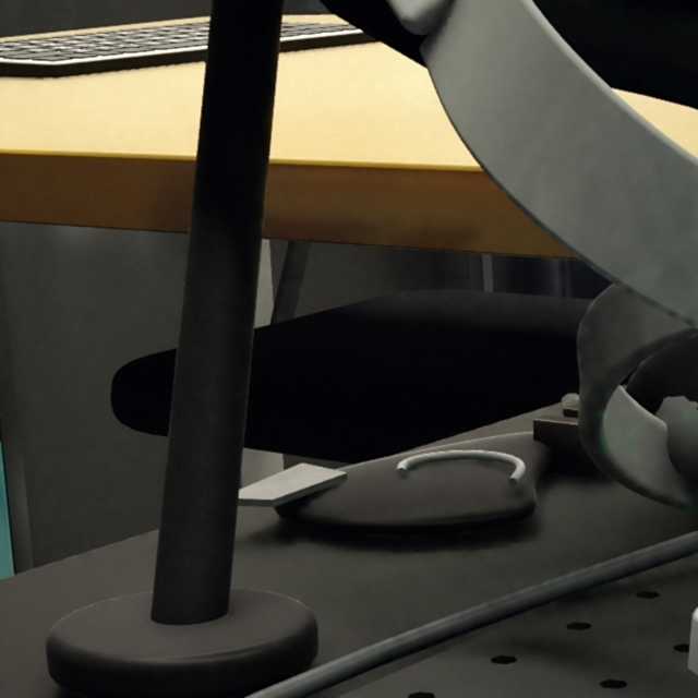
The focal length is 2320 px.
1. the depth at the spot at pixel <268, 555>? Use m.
0.573
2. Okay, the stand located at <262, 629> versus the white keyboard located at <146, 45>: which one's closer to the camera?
stand
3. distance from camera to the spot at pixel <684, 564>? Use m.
0.508
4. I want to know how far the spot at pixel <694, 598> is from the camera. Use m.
0.483
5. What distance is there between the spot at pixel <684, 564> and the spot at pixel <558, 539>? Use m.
0.073
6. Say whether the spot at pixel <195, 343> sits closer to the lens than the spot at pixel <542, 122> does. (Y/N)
N
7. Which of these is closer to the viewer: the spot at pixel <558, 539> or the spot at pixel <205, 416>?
spot at pixel <205, 416>
